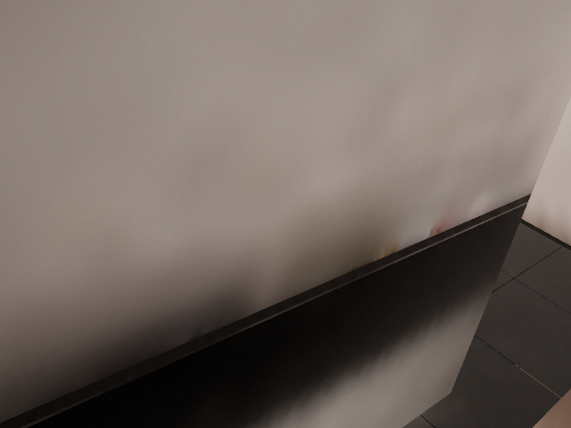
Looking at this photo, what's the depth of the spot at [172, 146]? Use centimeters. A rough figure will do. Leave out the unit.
67
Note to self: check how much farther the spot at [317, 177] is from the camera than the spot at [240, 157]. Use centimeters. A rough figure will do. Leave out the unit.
12
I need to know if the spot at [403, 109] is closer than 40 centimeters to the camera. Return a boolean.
False
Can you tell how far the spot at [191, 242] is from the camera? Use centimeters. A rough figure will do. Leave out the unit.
77
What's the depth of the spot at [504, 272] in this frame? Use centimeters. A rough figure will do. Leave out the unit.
241
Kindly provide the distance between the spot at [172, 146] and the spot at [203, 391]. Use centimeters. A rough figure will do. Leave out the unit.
47
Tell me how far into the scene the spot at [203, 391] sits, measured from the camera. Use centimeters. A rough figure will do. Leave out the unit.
95
